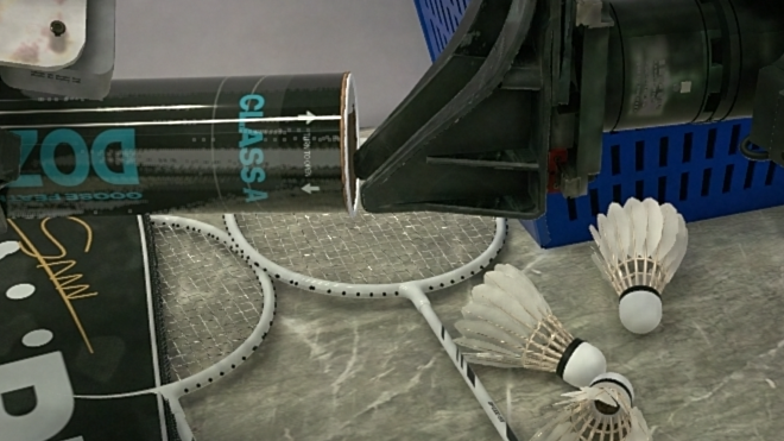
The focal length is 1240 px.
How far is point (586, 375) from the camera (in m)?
0.730
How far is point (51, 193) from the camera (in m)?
0.573
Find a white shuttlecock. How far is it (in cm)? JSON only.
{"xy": [653, 232], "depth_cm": 80.1}
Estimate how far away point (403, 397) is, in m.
0.750
